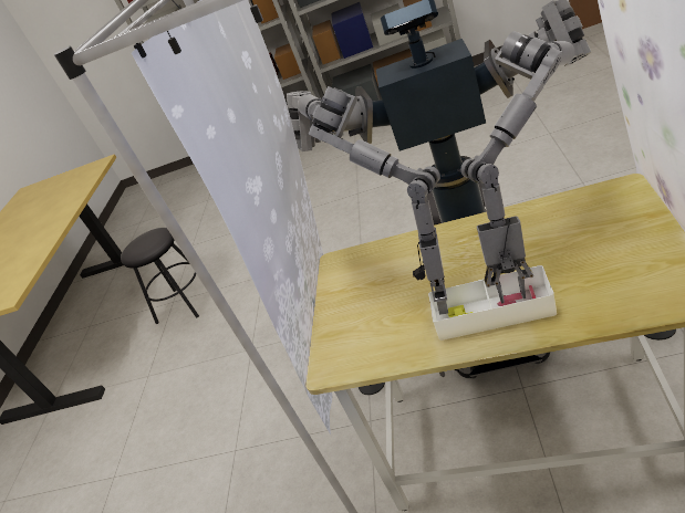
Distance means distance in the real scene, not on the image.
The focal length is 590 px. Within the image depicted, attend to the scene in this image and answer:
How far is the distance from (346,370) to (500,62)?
2.794ft

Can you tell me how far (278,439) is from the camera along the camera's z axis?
2.42m

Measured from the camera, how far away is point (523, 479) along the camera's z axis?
194.5 cm

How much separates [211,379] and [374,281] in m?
1.39

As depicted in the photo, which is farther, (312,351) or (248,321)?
(248,321)

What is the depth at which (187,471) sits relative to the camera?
2453mm

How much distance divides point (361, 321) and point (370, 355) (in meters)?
0.14

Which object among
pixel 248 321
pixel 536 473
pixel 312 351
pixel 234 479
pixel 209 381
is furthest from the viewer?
pixel 248 321

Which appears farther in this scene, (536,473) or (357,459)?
(357,459)

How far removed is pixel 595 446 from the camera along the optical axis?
1954mm

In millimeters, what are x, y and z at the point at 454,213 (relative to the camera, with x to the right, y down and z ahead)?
(375, -142, 1997)

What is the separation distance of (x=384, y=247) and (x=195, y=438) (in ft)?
4.36

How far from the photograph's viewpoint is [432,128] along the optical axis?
1.81m

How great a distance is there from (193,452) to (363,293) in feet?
4.16

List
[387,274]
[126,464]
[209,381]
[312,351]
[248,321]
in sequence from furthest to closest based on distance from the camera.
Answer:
[248,321] > [209,381] > [126,464] > [387,274] > [312,351]

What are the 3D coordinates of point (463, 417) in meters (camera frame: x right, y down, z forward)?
(0.453, 0.606, 2.211)

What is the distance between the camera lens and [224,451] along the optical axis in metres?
2.47

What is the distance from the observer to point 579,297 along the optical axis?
4.876ft

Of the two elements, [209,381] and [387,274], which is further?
[209,381]

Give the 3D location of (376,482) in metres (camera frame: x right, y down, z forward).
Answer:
(0.124, 0.821, 2.115)

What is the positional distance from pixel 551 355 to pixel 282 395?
49.67 inches

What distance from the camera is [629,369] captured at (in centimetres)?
213.7

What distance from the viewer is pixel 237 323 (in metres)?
1.33
